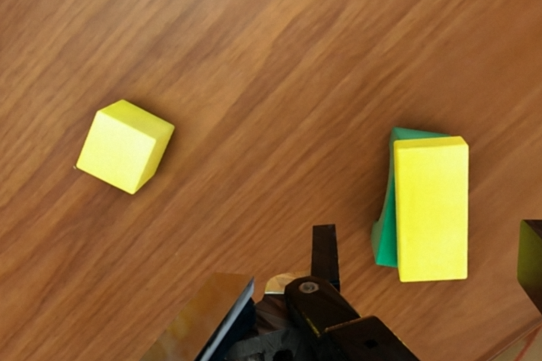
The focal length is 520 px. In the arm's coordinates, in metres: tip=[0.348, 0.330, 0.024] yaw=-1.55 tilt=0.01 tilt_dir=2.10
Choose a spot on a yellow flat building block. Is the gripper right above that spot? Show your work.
Yellow flat building block: at (420, 170)
Spot straight below the gripper: (403, 195)
Error right in the picture ≈ 0.007 m
Error up in the picture ≈ 0.010 m
Picture right, in the arm's axes = (cos(yaw), sin(yaw)) = (cos(-1.55), sin(-1.55)) = (0.021, -1.000)
Picture up, in the arm's axes = (-sin(yaw), cos(yaw)) = (1.000, 0.021)
Move = error right × picture right + error up × picture up = 0.007 × (0.021, -1.000) + 0.010 × (1.000, 0.021) = (0.010, -0.007) m
New position = tip + move = (0.348, 0.330) + (0.010, -0.007) = (0.358, 0.323) m
Length of the move = √(0.010² + (-0.007)²) = 0.012 m
Lined up (within 0.02 m)? 0.012 < 0.02, so yes
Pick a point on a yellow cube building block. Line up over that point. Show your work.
Yellow cube building block: at (132, 152)
Spot straight below the gripper: (403, 195)
Error right in the picture ≈ -0.117 m
Error up in the picture ≈ 0.017 m
Picture right, in the arm's axes = (cos(yaw), sin(yaw)) = (cos(-1.55), sin(-1.55)) = (0.021, -1.000)
Picture up, in the arm's axes = (-sin(yaw), cos(yaw)) = (1.000, 0.021)
Move = error right × picture right + error up × picture up = -0.117 × (0.021, -1.000) + 0.017 × (1.000, 0.021) = (0.015, 0.117) m
New position = tip + move = (0.348, 0.330) + (0.015, 0.117) = (0.363, 0.447) m
Length of the move = √(0.015² + 0.117²) = 0.118 m
Lined up before moving (within 0.02 m)? 0.118 ≥ 0.02, so no
